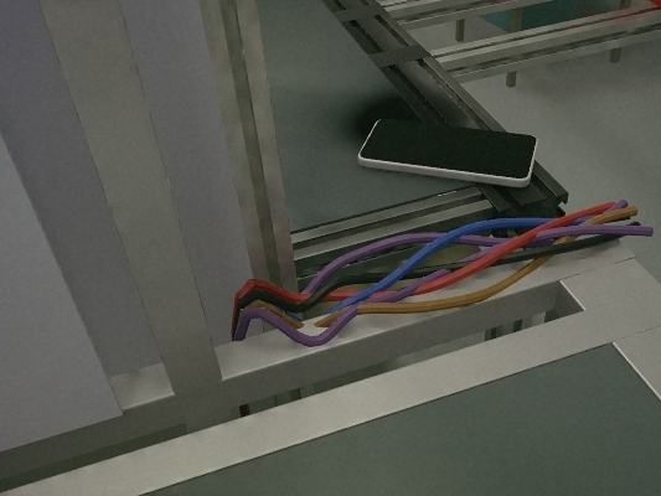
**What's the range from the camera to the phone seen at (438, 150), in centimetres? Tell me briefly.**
Roughly 59.0 centimeters from the viewpoint.

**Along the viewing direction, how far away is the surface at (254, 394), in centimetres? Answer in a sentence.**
The depth is 45.4 centimeters.

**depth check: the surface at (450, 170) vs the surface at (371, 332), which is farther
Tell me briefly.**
Farther: the surface at (450, 170)

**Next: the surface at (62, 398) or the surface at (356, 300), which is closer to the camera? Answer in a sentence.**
That would be the surface at (62, 398).

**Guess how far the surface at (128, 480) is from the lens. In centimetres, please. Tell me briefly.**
Estimated at 38.9 centimeters.

